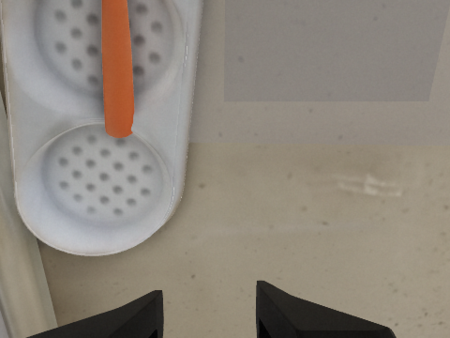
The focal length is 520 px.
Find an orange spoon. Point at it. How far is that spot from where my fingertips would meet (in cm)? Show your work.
Where the fingertips would meet: pixel (209, 302), depth ≈ 17.3 cm
Orange spoon: pixel (121, 112), depth ≈ 29.3 cm
Forward = object depth - fingertip depth = 29.3 - 17.3 = 12.0 cm
Right of the fingertips ≈ -5.4 cm
Down from the fingertips ≈ -7.7 cm
Total distance = √(forward² + right² + down²) = √(12.0² + (-5.4)² + (-7.7)²) = 15.2 cm
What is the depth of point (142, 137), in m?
0.303
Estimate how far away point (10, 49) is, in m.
0.260
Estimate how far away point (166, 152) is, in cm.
30.8
